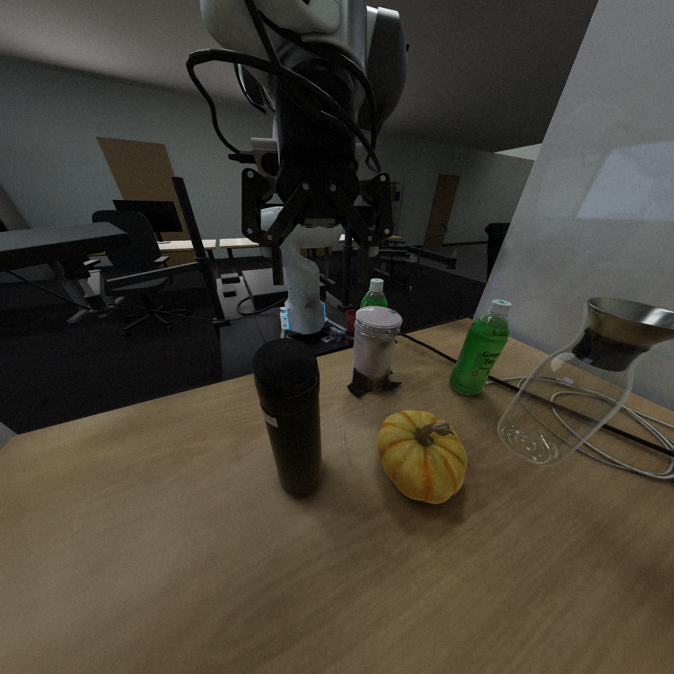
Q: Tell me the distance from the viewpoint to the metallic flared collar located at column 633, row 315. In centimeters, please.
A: 25.1 cm
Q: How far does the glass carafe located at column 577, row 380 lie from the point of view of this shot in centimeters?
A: 25.8 cm
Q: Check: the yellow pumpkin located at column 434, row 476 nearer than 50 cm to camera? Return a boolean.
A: true
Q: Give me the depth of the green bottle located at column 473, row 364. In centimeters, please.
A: 41.8 cm
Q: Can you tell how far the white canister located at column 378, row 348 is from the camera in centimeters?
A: 40.2 cm
